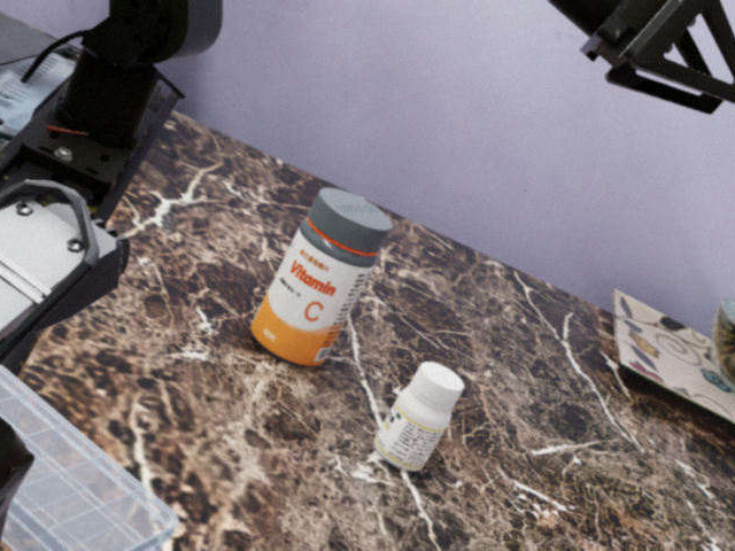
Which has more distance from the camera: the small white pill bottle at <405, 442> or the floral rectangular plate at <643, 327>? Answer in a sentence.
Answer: The more distant is the floral rectangular plate.
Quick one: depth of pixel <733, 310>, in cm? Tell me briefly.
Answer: Maybe 115.5cm.
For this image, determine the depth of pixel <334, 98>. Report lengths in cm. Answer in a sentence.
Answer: I'd estimate 117.2cm.
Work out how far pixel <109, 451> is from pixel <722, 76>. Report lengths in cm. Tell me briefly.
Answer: Just about 78.0cm.
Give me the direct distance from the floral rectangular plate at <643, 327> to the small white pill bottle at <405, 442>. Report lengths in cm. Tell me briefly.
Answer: Just about 50.4cm.
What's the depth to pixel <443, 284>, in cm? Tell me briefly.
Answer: Around 103.9cm.
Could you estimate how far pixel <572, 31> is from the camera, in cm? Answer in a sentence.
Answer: It's about 114.7cm away.
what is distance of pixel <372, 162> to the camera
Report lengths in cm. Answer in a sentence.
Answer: I'd say 119.6cm.
